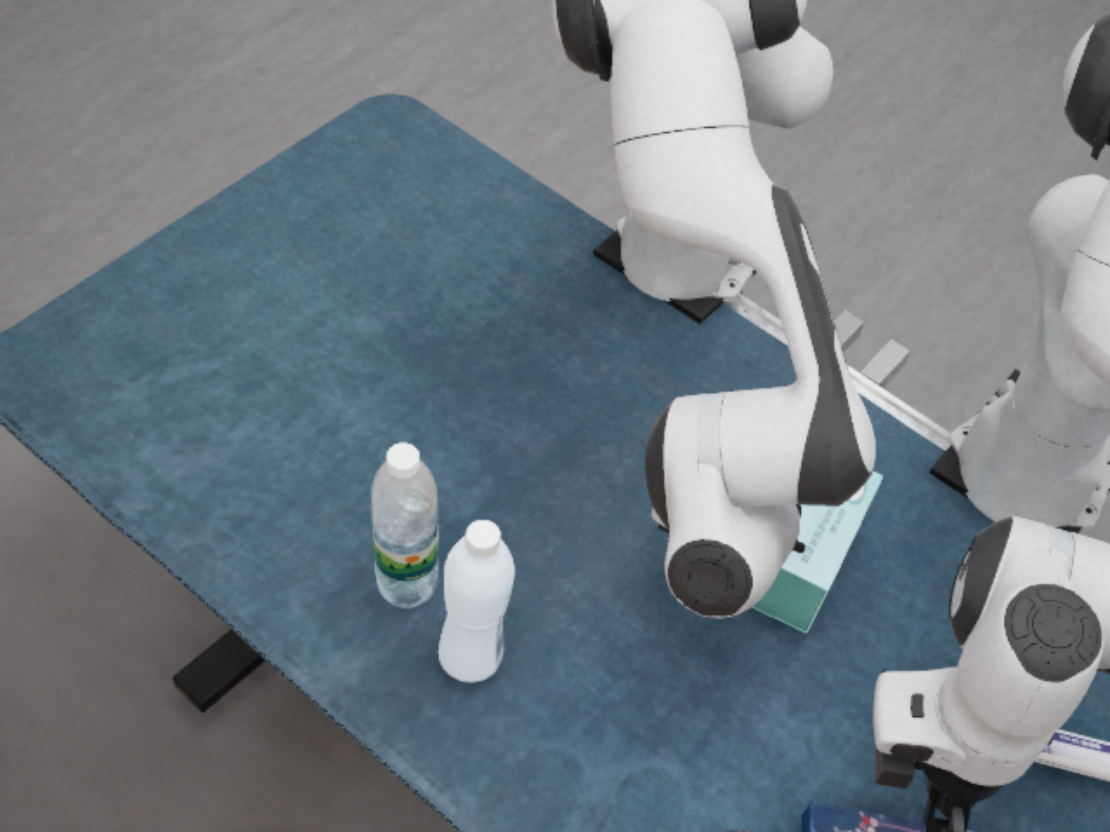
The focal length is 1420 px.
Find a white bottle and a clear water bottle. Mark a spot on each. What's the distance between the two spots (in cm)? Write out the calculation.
White bottle: pixel (479, 600), depth: about 129.9 cm
Clear water bottle: pixel (417, 517), depth: about 134.6 cm
Gap in the image plane: about 9.5 cm
Depth gap = 134.6 - 129.9 = 4.7 cm
Total distance = sqrt(gap in the image plane^2 + depth gap^2) = sqrt(9.5^2 + 4.7^2) = 10.6 cm
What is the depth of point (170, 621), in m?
2.279
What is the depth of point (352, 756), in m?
2.162
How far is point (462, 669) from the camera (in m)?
1.411
